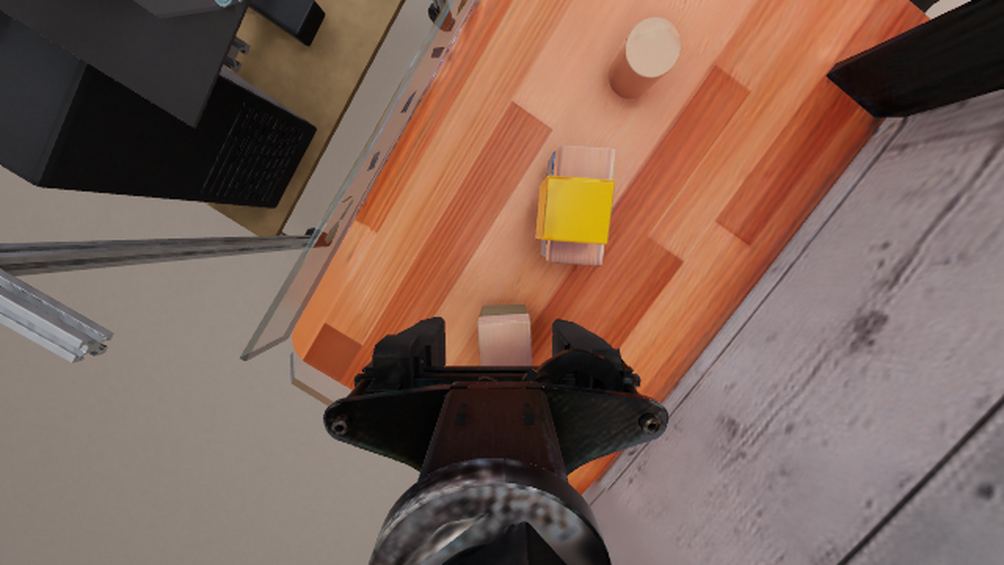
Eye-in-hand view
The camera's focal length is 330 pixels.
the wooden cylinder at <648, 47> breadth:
0.028 metres.
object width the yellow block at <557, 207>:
0.033 metres.
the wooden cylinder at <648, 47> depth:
0.172 metres.
